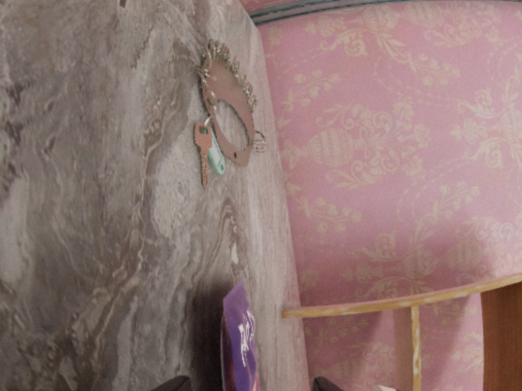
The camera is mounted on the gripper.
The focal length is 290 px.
Lining the jaws up with pixel (158, 181) requires a translation of 5.9 centimetres to the left and 9.1 centimetres up.
Lining the jaws up with pixel (90, 92) requires a translation of 8.0 centimetres to the left and 13.5 centimetres up.
Lining the jaws up with the brown keyring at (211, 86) requires a translation of 4.2 centimetres to the left and 18.4 centimetres up.
